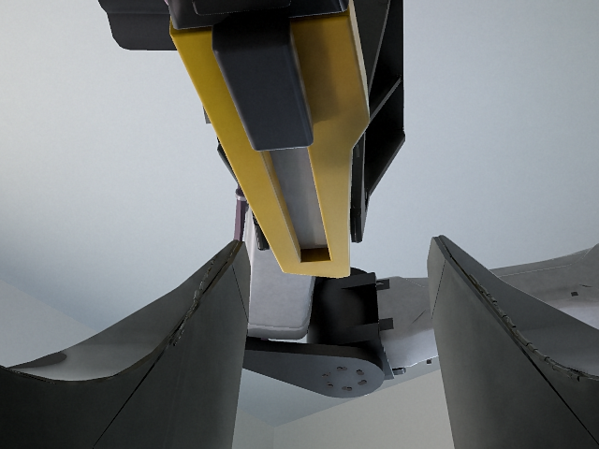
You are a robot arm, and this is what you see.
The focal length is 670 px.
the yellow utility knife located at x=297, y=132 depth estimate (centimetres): 13
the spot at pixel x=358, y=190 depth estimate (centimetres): 19
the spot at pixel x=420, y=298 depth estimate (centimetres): 53
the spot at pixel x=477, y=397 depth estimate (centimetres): 11
